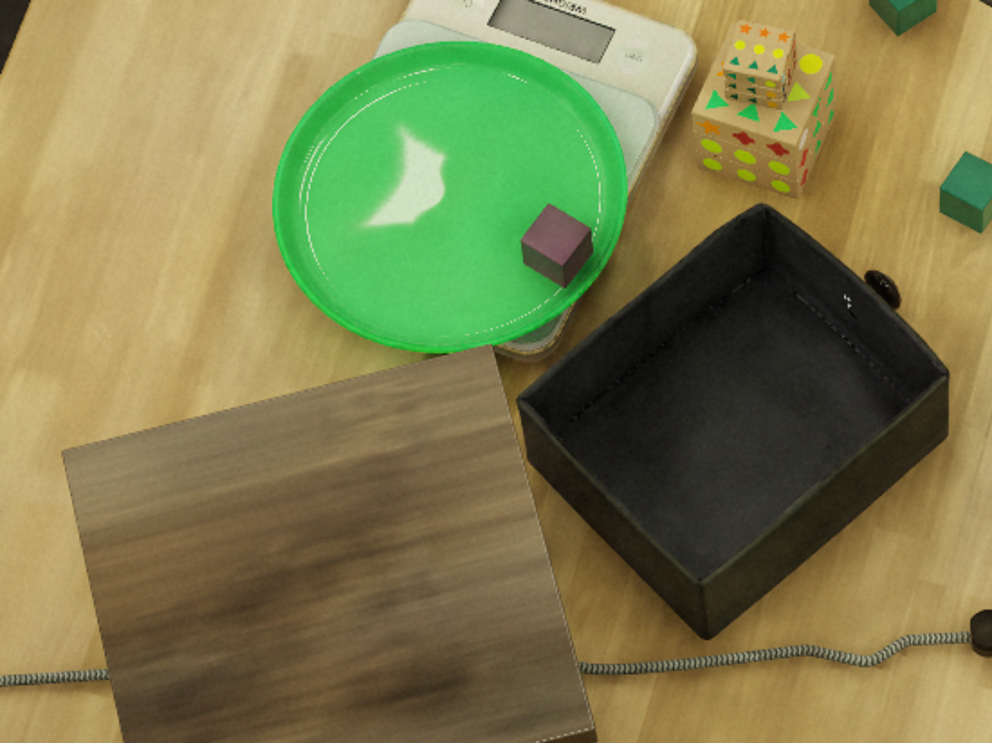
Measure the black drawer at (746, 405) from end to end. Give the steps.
Actual size ≈ 19.0 cm
Opposite edges: (597, 533), (892, 281)
Size in the image = √((892 − 597)² + (533 − 281)²) = 388 px
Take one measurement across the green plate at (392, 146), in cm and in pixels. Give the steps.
Actual size ≈ 17.7 cm
Opposite edges: (272, 197), (627, 197)
Size in the image = 627 − 272 = 355 px
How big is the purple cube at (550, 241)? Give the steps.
Actual size ≈ 3.4 cm
Opposite edges: (528, 228), (585, 263)
Size in the image = √((585 − 528)² + (263 − 228)²) = 67 px
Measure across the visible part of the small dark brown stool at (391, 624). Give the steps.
Actual size ≈ 20.0 cm
Opposite edges: (113, 693), (557, 583)
Size in the image = √((557 − 113)² + (693 − 583)²) = 457 px
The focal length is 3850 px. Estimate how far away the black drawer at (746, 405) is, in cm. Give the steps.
Distance from the camera = focal length × actual size / size in the image = 3850 × 19.0 / 388 = 188.5 cm
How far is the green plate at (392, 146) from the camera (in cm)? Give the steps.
Distance from the camera = focal length × actual size / size in the image = 3850 × 17.7 / 355 = 192.0 cm
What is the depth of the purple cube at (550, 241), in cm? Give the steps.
Distance from the camera = focal length × actual size / size in the image = 3850 × 3.4 / 67 = 195.4 cm
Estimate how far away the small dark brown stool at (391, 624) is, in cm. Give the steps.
Distance from the camera = focal length × actual size / size in the image = 3850 × 20.0 / 457 = 168.5 cm
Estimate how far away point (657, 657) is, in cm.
184.1
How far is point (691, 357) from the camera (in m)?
1.893
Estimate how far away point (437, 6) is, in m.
1.978
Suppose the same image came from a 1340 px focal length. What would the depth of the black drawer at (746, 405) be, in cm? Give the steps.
Distance from the camera = focal length × actual size / size in the image = 1340 × 19.0 / 388 = 65.6 cm
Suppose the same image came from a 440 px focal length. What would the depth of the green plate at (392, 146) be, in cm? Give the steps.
Distance from the camera = focal length × actual size / size in the image = 440 × 17.7 / 355 = 21.9 cm
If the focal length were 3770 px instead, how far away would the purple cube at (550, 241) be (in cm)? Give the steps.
Distance from the camera = focal length × actual size / size in the image = 3770 × 3.4 / 67 = 191.3 cm
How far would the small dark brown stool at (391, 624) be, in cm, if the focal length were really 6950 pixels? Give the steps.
Distance from the camera = focal length × actual size / size in the image = 6950 × 20.0 / 457 = 304.2 cm
